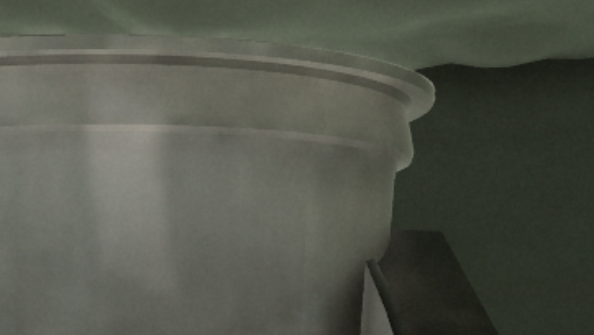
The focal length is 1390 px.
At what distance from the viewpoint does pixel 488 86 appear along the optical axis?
0.23 m

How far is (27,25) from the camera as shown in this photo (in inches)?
7.09

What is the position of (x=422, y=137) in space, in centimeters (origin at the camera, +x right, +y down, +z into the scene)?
(2.0, -0.5, 22.8)

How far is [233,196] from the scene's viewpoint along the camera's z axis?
88 millimetres

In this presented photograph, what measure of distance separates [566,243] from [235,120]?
5.84 inches

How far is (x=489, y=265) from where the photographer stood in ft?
0.75

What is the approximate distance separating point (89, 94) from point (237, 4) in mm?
68

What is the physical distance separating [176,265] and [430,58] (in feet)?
0.44

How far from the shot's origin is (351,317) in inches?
3.78

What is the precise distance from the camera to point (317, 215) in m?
0.09

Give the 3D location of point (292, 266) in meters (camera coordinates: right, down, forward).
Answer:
(0.000, 0.006, 0.091)

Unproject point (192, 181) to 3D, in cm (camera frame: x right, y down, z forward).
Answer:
(-0.7, 0.1, 8.7)

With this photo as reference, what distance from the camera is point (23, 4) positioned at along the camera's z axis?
16.3cm

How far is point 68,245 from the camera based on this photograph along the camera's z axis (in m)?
0.09

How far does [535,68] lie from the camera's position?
0.739 ft
